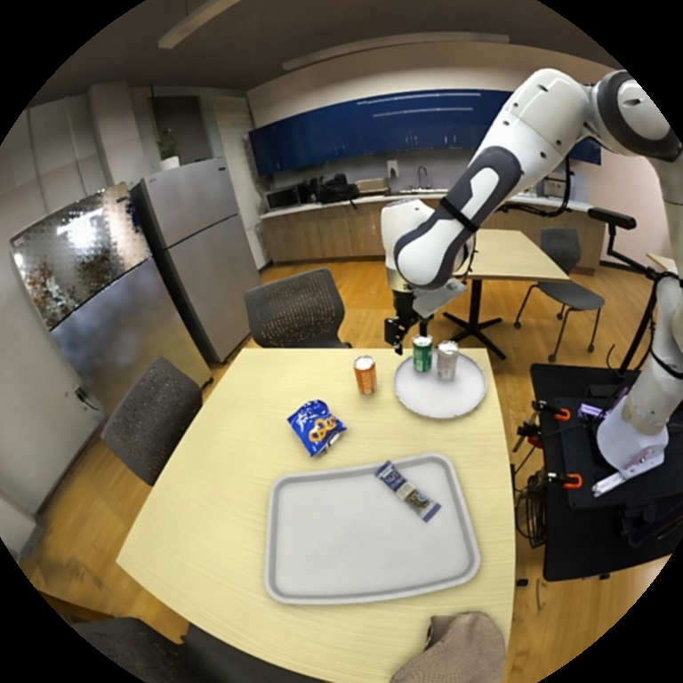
**Question:** Compute the depth of the green soda can at (423,365) in camera coordinates. Tell me briefly.
**Answer:** 73.8 cm, roughly.

**Question:** Camera-to-round plate at (434,397) range? Answer in a sentence.
**Answer:** Its depth is about 68.3 cm.

**Question:** Need to know the nearer one: the grey tray at (338,560) or the spot at (200,341). Answer in a sentence.
**Answer:** I'd say the grey tray at (338,560).

